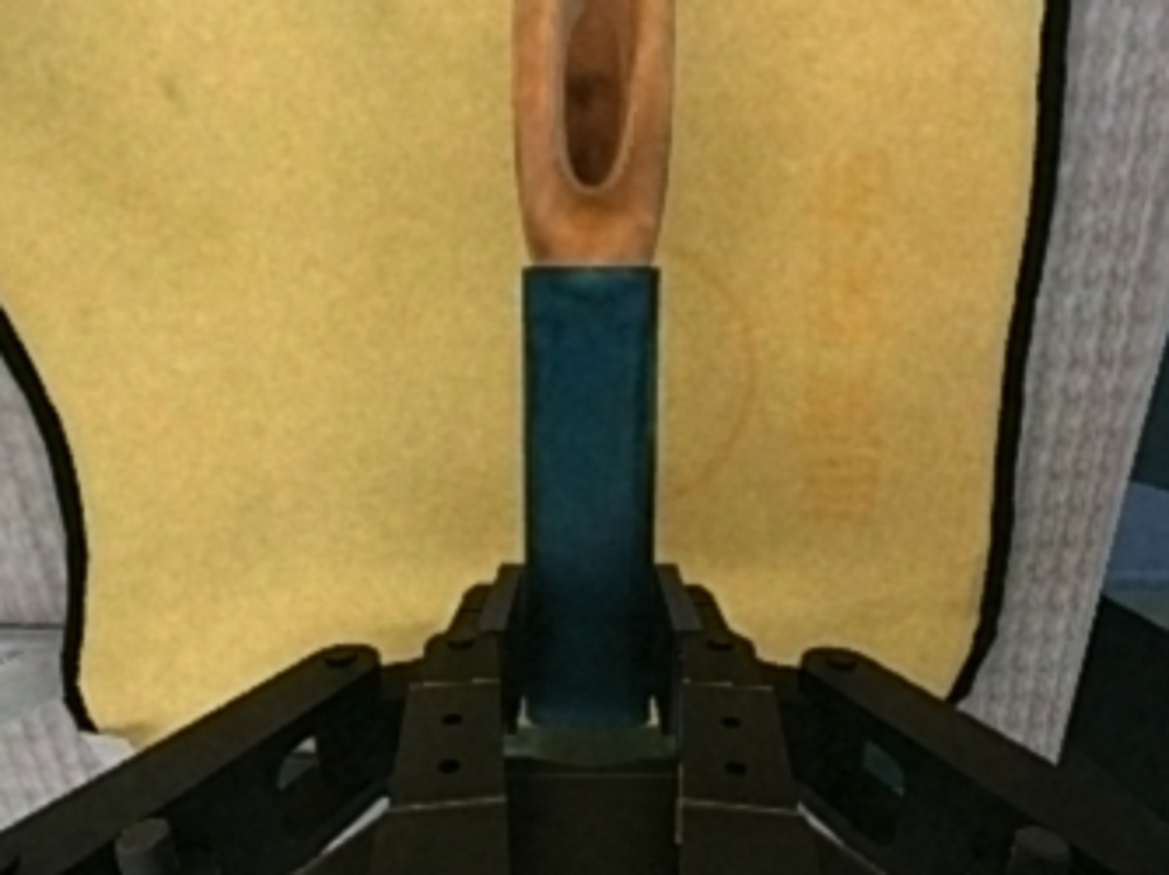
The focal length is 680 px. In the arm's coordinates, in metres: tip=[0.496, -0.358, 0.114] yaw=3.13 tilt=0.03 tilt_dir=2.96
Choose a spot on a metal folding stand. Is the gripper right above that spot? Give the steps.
Metal folding stand: pixel (36, 680)
Spot straight below the gripper: (583, 532)
Error right in the picture ≈ -0.158 m
Error up in the picture ≈ -0.037 m
Picture right, in the arm's axes = (cos(yaw), sin(yaw)) = (cos(3.13), sin(3.13)) = (-1.000, 0.012)
Picture up, in the arm's axes = (-sin(yaw), cos(yaw)) = (-0.012, -1.000)
Move = error right × picture right + error up × picture up = -0.158 × (-1.000, 0.012) + (-0.037) × (-0.012, -1.000) = (0.158, 0.035) m
Target = tip + move = (0.496, -0.358) + (0.158, 0.035) = (0.654, -0.323) m
Length of the move = √(0.158² + 0.035²) = 0.162 m
Lined up (within 0.02 m)? 0.162 ≥ 0.02, so no
